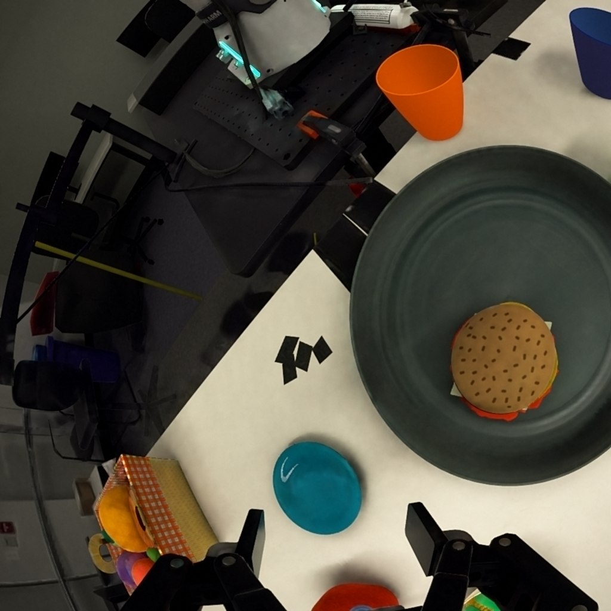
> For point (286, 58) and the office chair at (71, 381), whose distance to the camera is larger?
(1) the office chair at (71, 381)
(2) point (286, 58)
(1) the office chair at (71, 381)
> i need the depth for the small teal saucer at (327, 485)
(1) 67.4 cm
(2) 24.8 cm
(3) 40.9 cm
(2) 24.8 cm
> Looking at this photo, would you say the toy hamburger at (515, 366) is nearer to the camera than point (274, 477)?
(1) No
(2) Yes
(2) Yes
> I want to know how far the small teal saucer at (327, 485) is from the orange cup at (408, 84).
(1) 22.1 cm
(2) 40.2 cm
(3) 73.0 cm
(2) 40.2 cm
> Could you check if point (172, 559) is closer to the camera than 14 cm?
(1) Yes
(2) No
(1) Yes
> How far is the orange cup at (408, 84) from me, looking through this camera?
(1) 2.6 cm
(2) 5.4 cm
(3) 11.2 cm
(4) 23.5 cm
(4) 23.5 cm
